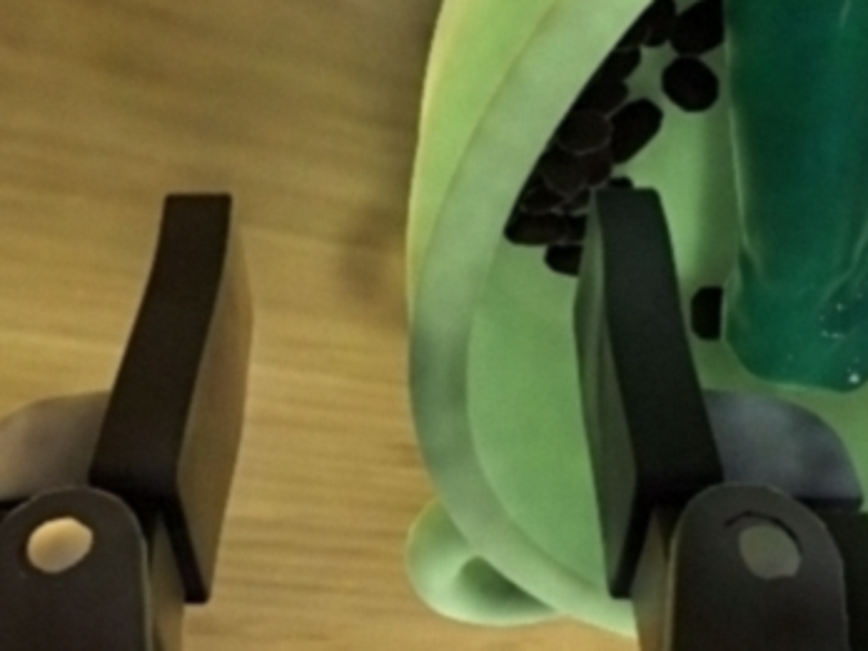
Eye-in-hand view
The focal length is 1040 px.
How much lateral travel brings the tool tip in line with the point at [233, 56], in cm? left: 2.4
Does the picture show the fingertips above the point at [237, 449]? yes
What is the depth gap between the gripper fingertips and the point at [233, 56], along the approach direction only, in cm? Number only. 3.1
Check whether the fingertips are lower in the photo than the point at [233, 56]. yes
